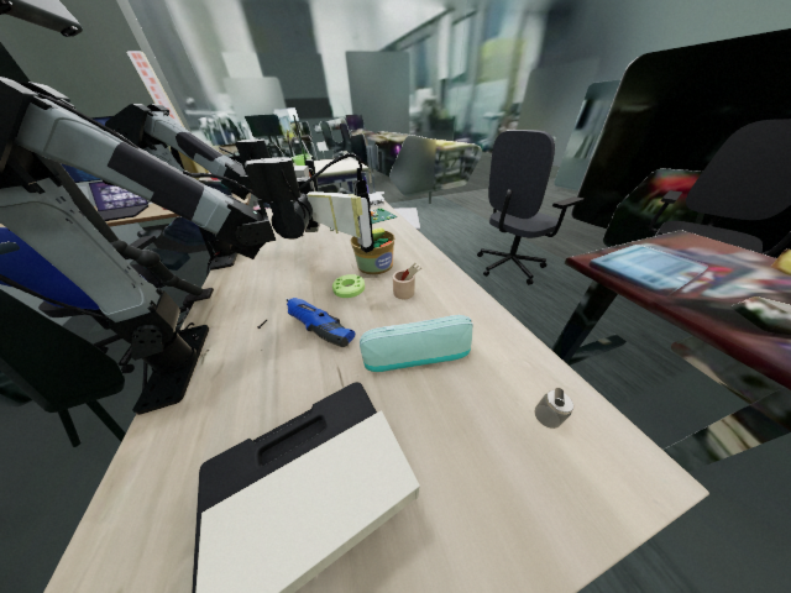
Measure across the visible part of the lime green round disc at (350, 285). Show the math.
Actual size ≈ 8.9 cm
Endpoints: (332, 285), (364, 285)
Size in pixels = 364 - 332 = 32 px
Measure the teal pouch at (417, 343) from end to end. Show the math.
Actual size ≈ 20.9 cm
Endpoints: (360, 353), (471, 334)
Size in pixels = √((471 - 360)² + (353 - 334)²) = 113 px
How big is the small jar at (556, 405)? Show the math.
Actual size ≈ 6.0 cm
Endpoints: (540, 422), (567, 395)
Size in pixels = √((567 - 540)² + (422 - 395)²) = 38 px
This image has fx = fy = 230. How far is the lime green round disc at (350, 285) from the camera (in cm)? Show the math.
Distance = focal length · actual size / size in pixels = 230 · 8.9 / 32 = 64.0 cm
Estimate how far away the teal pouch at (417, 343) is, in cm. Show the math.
Distance = focal length · actual size / size in pixels = 230 · 20.9 / 113 = 42.5 cm
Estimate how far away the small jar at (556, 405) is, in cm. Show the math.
Distance = focal length · actual size / size in pixels = 230 · 6.0 / 38 = 36.3 cm
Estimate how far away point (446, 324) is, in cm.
42.0
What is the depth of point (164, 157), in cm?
63.6
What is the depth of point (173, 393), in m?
0.415
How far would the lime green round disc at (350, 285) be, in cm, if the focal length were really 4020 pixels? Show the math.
Distance = focal length · actual size / size in pixels = 4020 · 8.9 / 32 = 1118.1 cm
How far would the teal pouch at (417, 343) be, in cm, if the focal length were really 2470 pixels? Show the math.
Distance = focal length · actual size / size in pixels = 2470 · 20.9 / 113 = 456.8 cm
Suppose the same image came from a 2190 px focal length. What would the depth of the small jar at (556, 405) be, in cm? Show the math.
Distance = focal length · actual size / size in pixels = 2190 · 6.0 / 38 = 345.8 cm
